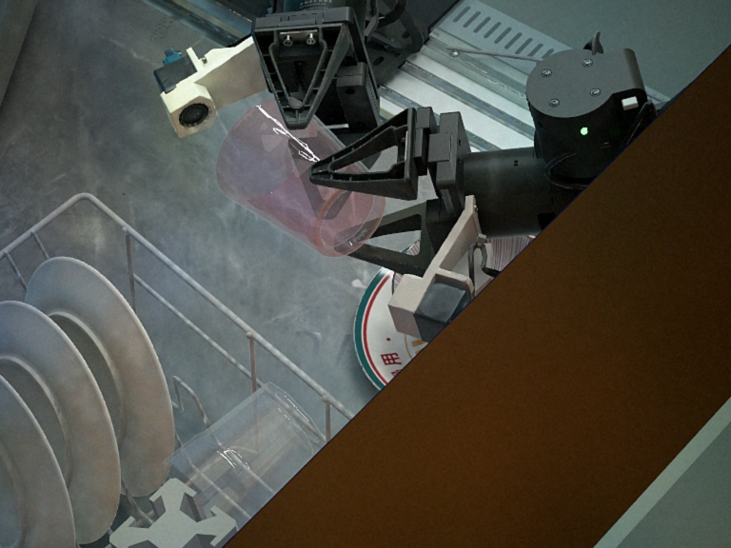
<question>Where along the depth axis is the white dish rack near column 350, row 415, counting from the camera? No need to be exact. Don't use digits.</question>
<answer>two hundred two centimetres</answer>
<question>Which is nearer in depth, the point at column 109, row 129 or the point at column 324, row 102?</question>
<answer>the point at column 324, row 102</answer>
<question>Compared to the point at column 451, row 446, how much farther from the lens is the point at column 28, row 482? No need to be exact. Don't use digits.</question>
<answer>one hundred two centimetres</answer>
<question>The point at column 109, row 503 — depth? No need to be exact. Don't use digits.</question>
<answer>two hundred six centimetres</answer>
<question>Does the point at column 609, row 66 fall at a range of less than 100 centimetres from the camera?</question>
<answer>no</answer>
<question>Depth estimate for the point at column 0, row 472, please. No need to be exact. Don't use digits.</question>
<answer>two hundred five centimetres</answer>
